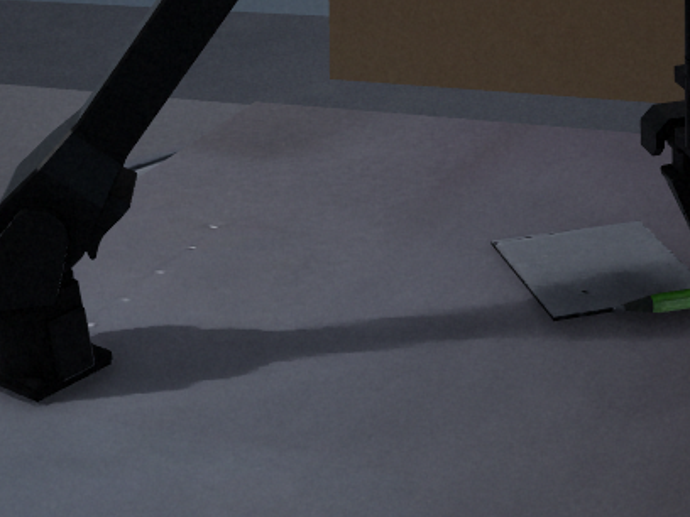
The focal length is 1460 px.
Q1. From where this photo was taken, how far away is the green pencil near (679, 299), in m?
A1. Approx. 0.932 metres.

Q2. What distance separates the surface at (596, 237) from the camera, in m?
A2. Approx. 1.048 metres.

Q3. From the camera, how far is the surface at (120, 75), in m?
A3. Approx. 0.843 metres.

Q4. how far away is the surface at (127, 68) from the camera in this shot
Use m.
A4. Approx. 0.842 metres.

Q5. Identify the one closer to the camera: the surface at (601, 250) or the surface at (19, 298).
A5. The surface at (19, 298).

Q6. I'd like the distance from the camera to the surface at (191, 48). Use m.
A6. Approx. 0.839 metres.

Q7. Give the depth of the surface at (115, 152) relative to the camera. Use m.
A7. Approx. 0.862 metres.

